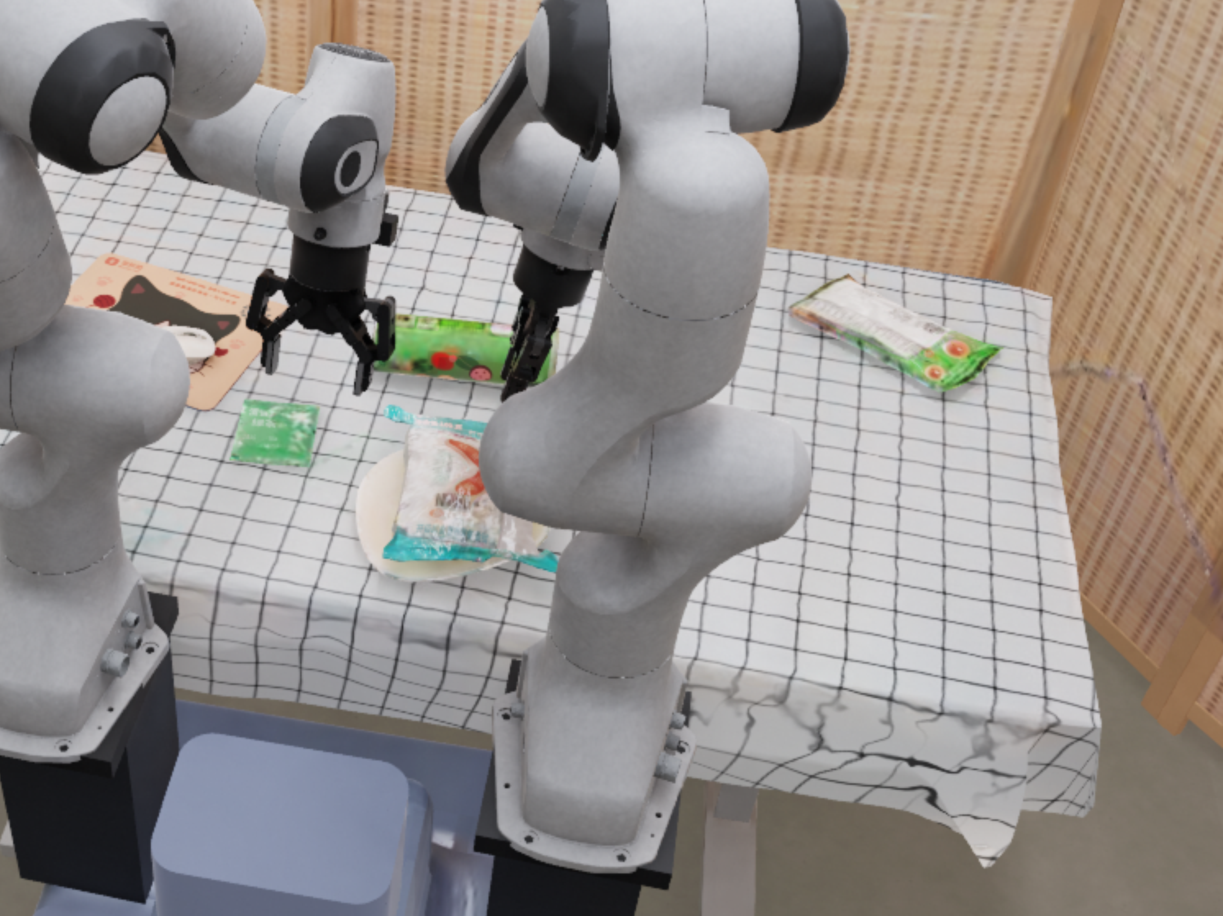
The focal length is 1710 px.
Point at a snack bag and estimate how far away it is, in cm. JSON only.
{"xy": [905, 331], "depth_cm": 197.7}
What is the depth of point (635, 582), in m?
1.370
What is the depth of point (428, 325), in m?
1.906
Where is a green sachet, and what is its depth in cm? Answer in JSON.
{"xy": [272, 441], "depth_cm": 185.6}
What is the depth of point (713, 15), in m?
1.126
